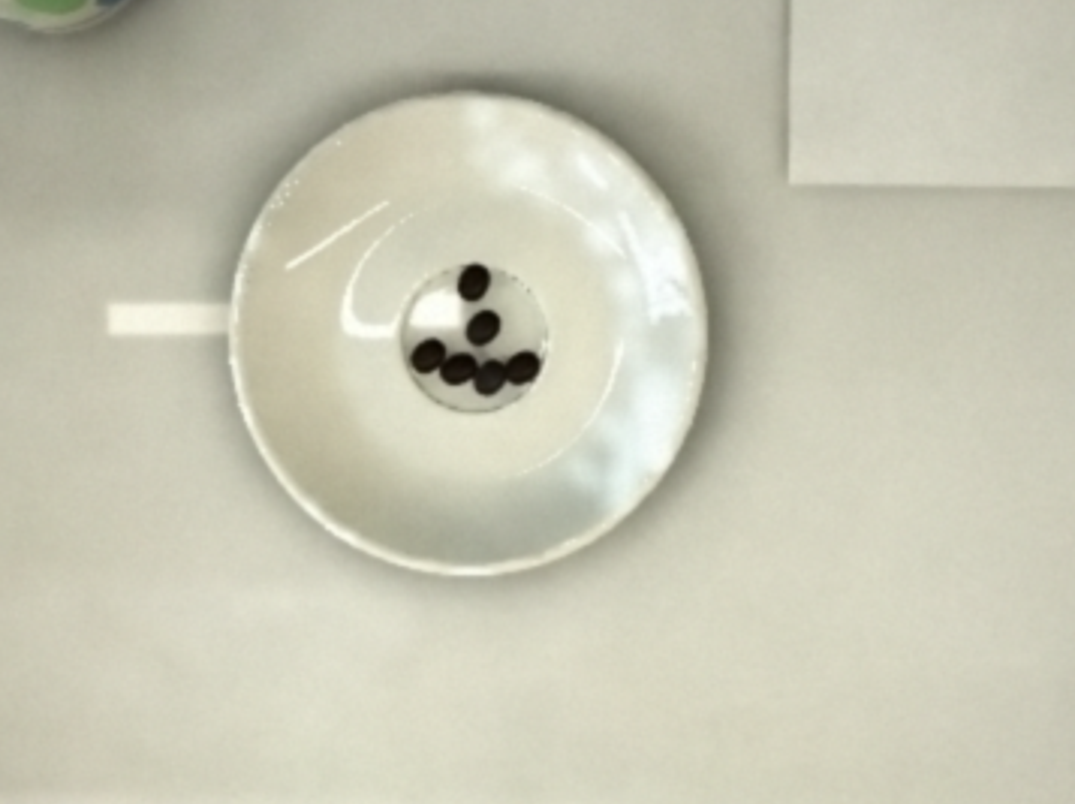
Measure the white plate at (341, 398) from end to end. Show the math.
Real span ~ 12.0 cm
Endpoints: (468, 90), (468, 575)
Span in the image = 575 - 90 = 485 px
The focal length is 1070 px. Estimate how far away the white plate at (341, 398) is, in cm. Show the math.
Depth = focal length * real span / span in the image = 1070 * 12.0 / 485 = 26.5 cm
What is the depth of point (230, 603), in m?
0.29
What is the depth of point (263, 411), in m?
0.27
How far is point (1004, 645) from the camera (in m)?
0.28
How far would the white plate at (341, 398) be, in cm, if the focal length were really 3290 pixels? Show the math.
Depth = focal length * real span / span in the image = 3290 * 12.0 / 485 = 81.4 cm
